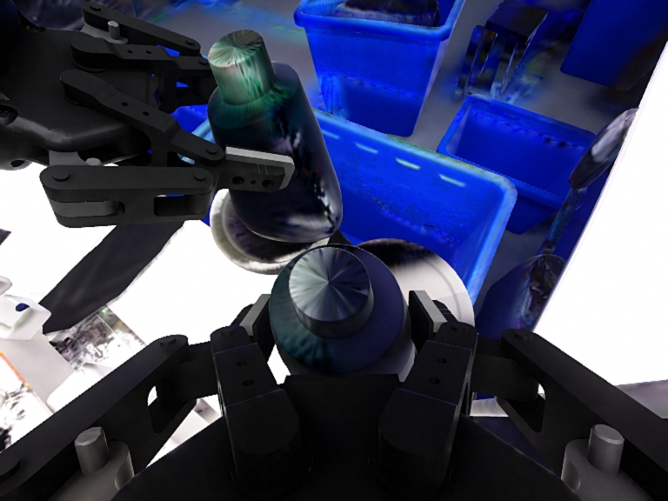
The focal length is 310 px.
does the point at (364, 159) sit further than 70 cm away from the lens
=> yes
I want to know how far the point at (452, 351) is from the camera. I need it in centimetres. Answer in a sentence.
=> The depth at the point at (452, 351) is 8.3 cm.
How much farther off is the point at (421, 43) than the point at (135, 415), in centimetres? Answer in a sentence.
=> Relative to the camera, the point at (421, 43) is deeper than the point at (135, 415) by 133.4 cm.
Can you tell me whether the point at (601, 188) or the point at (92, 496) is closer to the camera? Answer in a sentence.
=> In this photo, of the point at (601, 188) and the point at (92, 496), the one closer to the camera is the point at (92, 496).
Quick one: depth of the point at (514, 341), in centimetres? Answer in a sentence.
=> The distance from the camera to the point at (514, 341) is 9.7 cm.
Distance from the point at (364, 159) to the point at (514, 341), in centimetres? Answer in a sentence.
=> Taking depth into account, the point at (514, 341) and the point at (364, 159) are 113.8 cm apart.
